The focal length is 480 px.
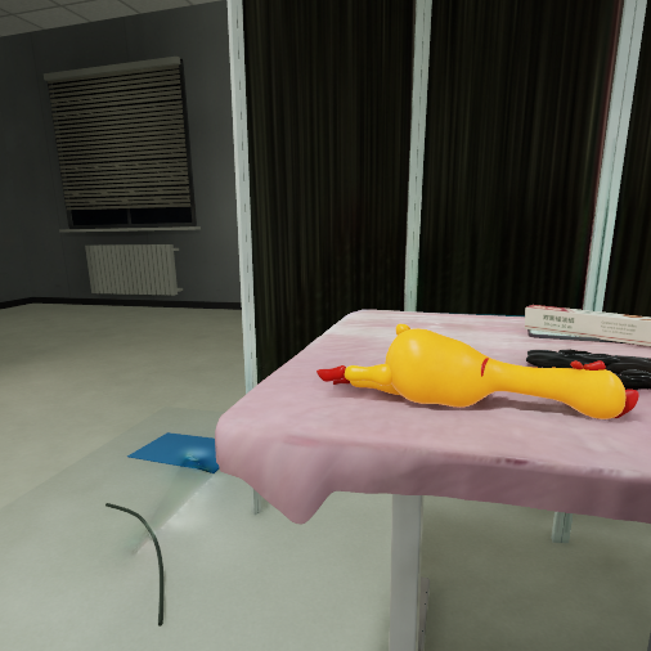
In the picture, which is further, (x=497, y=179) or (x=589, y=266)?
(x=497, y=179)

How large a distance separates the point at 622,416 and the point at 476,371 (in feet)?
0.503

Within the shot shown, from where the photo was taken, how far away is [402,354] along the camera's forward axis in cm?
54.0

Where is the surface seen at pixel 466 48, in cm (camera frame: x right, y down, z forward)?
(37.9, -72.6, 130.7)

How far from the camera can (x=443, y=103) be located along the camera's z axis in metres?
1.365

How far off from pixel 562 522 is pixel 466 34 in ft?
4.469

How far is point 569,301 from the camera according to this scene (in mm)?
1244

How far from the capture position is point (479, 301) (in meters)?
1.385

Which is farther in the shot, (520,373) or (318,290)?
(318,290)

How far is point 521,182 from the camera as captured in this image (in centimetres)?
127.0

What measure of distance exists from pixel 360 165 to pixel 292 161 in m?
0.196

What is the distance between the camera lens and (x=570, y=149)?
1193mm

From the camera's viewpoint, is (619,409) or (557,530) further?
(557,530)

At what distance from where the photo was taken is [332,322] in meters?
1.462

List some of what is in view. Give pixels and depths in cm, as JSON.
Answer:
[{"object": "yellow rubber chicken", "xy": [417, 363], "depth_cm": 52.8}]

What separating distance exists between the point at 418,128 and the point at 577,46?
41.1 centimetres

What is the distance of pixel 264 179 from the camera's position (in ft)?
4.406

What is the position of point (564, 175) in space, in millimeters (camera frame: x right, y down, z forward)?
(597, -365, 1210)
